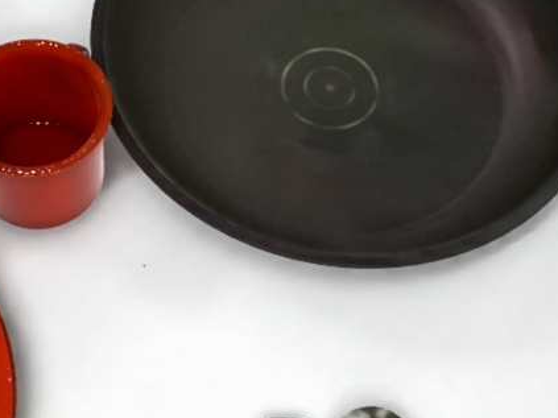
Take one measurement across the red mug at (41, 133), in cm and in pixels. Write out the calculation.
Real size ≈ 11.3 cm
Edge pixels: (5, 43), (75, 218)
Apparent size = √((75 - 5)² + (218 - 43)²) = 188 px
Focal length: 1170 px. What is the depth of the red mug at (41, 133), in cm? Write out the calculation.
Distance = focal length × real size / apparent size = 1170 × 11.3 / 188 = 70.3 cm
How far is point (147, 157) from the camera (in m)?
0.68
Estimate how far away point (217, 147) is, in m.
0.74
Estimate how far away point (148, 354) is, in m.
0.68
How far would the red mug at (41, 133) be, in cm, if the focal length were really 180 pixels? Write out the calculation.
Distance = focal length × real size / apparent size = 180 × 11.3 / 188 = 10.8 cm
